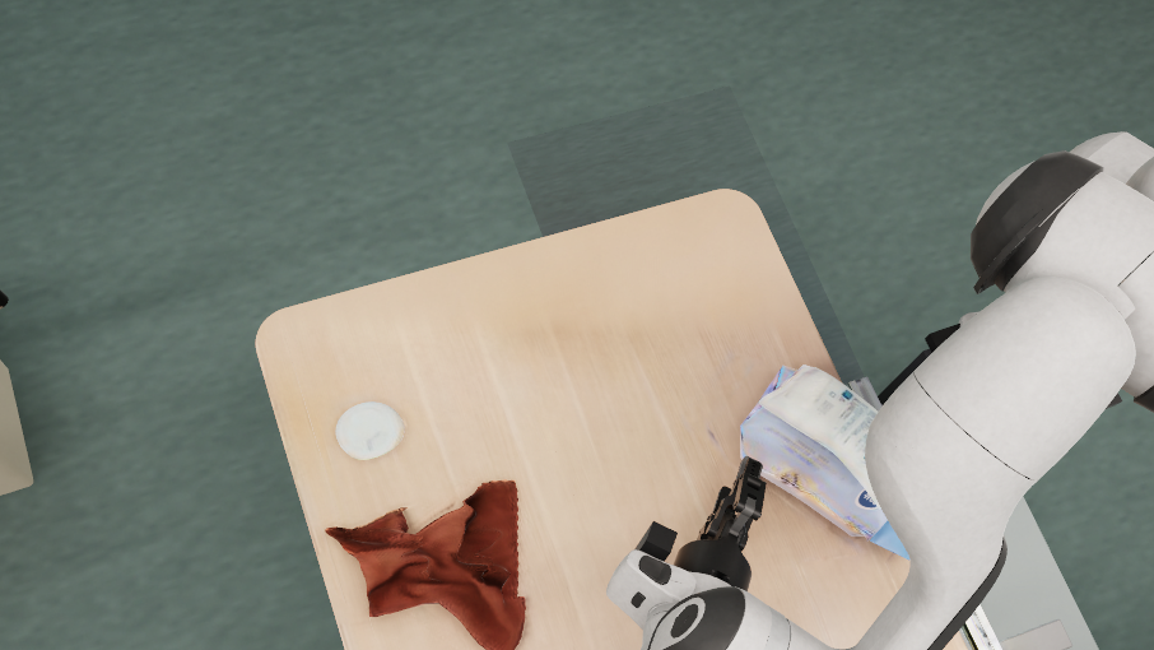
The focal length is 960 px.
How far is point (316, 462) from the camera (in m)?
1.16
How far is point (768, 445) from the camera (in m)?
1.13
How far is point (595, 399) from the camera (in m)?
1.21
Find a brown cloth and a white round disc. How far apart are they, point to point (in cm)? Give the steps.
Brown cloth: at (438, 558), depth ≈ 110.9 cm
White round disc: at (377, 427), depth ≈ 117.7 cm
Offset across the image ≈ 17.7 cm
Depth offset = 117.7 - 110.9 = 6.8 cm
Straight-line distance = √(offset across the image² + depth offset²) = √(17.7² + 6.8²) = 19.0 cm
